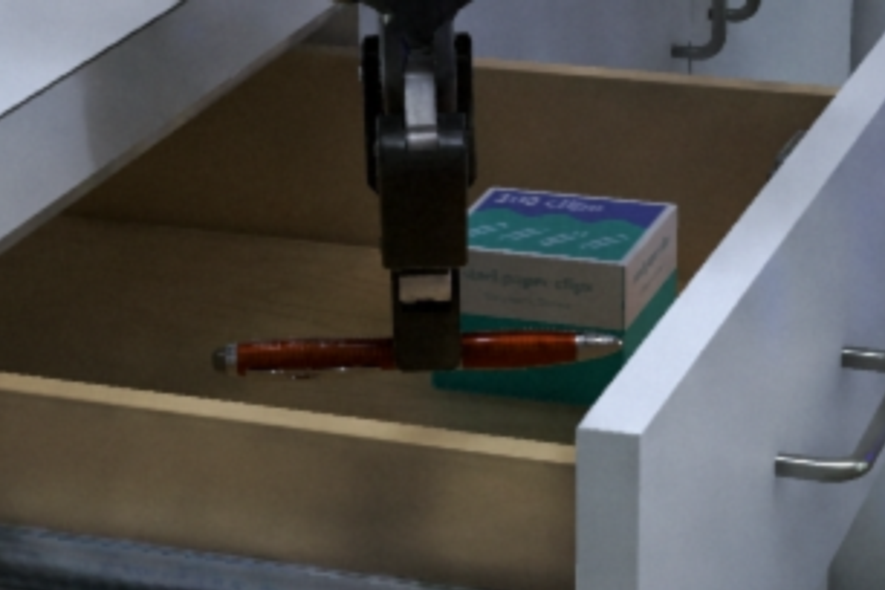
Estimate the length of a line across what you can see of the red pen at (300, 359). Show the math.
True span ≈ 6.0 cm
Edge pixels: (211, 362), (393, 357)
Span in pixels = √((393 − 211)² + (362 − 357)²) = 182 px
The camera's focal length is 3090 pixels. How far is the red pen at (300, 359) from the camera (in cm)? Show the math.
Depth = focal length × true span / span in pixels = 3090 × 6.0 / 182 = 101.9 cm
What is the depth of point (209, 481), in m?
0.928
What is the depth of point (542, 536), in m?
0.897
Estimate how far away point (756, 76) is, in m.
1.897
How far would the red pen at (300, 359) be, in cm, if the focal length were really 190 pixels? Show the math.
Depth = focal length × true span / span in pixels = 190 × 6.0 / 182 = 6.3 cm
